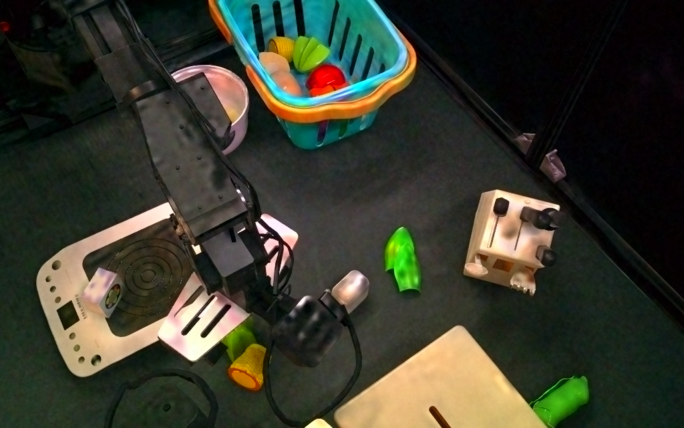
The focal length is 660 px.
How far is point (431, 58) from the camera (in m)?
0.94
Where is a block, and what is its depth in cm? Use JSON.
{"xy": [102, 289], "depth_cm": 67.3}
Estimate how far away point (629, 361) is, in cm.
72.9
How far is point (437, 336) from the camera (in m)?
0.74
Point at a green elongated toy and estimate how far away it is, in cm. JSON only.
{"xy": [554, 410], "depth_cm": 66.1}
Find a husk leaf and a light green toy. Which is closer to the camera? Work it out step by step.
Husk leaf: at (407, 259), depth ≈ 76.4 cm
Light green toy: at (308, 53), depth ≈ 90.7 cm
Comparison: 76.4 < 90.7
Closer to the camera: husk leaf
